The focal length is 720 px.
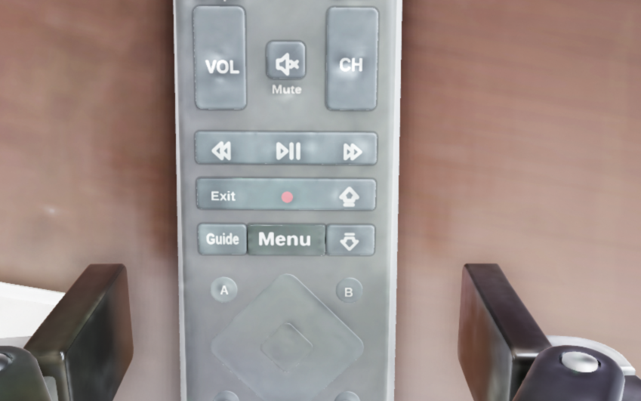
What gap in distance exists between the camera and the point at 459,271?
6.66 inches

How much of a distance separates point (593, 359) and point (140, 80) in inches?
4.17

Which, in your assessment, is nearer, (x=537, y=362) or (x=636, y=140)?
(x=537, y=362)

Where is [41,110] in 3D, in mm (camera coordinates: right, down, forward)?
(-61, -20, 156)

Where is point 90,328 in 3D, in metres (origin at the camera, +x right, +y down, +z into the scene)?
(-0.038, 0.021, 0.119)

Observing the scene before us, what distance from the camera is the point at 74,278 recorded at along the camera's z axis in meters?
0.168

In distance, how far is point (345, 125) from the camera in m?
0.142

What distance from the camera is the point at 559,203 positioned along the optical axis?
0.165 meters

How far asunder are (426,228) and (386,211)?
0.077ft

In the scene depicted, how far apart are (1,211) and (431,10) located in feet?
0.346

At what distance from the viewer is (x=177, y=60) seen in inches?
5.47

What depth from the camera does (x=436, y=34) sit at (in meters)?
0.153

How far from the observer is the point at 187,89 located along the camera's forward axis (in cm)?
14.0

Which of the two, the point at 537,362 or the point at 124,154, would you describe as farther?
the point at 124,154

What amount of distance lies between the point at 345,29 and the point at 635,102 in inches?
2.71

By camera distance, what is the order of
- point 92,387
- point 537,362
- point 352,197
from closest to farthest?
point 537,362, point 92,387, point 352,197

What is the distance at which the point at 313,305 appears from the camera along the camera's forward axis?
5.89 inches

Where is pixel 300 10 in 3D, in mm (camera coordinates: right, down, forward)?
(-4, -36, 136)

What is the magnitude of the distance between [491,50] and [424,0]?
18 millimetres

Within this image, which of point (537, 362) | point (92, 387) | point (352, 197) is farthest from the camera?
point (352, 197)

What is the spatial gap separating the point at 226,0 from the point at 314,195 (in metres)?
0.041

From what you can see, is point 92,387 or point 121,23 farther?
point 121,23

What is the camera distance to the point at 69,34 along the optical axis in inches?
5.97
